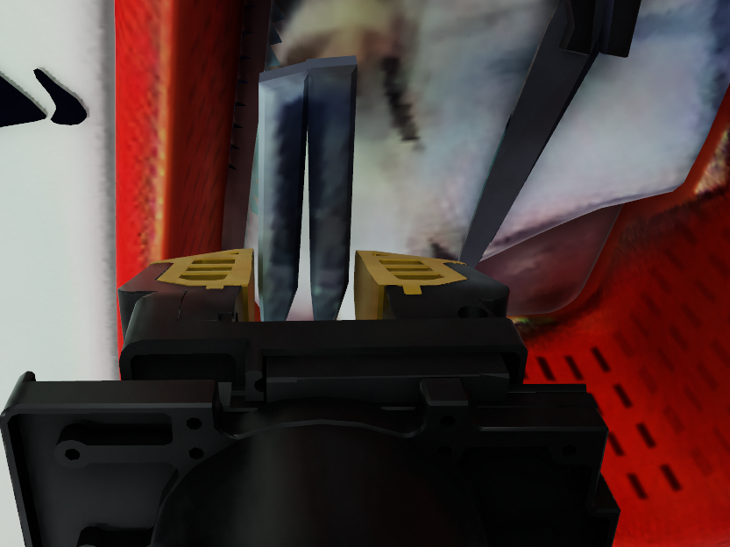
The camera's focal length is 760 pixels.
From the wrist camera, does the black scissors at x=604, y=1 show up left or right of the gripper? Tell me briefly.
The black scissors lie to the gripper's right.
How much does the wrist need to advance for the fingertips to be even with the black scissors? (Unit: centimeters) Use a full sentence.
To be level with the black scissors, the gripper must still advance 9.5 centimeters.
